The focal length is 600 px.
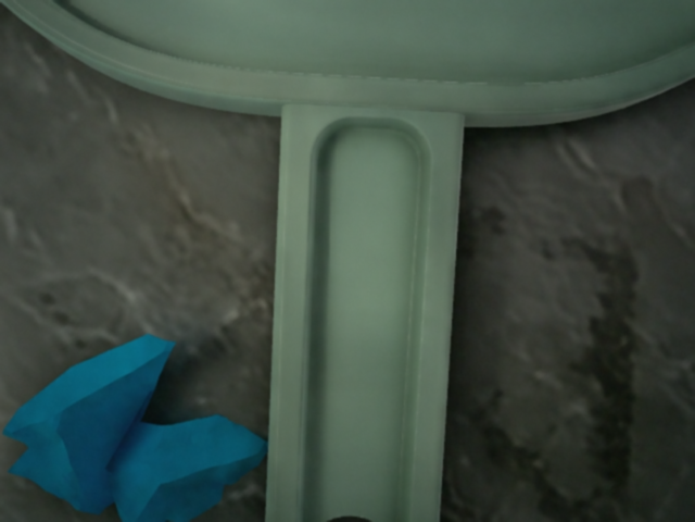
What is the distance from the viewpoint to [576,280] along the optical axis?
85 millimetres

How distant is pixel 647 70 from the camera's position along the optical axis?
0.072 metres

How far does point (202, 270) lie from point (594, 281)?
5.5cm

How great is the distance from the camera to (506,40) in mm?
74

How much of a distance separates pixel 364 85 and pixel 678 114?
4.7 cm

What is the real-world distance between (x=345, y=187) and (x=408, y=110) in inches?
0.48

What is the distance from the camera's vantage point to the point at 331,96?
7.1 cm

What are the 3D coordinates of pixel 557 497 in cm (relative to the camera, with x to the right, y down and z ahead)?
(3.0, 3.4, 8.6)

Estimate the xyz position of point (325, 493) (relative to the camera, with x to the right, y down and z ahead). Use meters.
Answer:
(-0.003, 0.030, 0.077)

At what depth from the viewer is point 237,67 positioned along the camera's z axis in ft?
0.233

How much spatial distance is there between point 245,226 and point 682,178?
0.062 m

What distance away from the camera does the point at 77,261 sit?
3.25 inches

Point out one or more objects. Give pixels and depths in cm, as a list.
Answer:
- blue paper scrap (106,444): 7.9 cm

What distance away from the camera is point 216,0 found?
0.241ft

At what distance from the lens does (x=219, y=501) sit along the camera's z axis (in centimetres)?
8.4
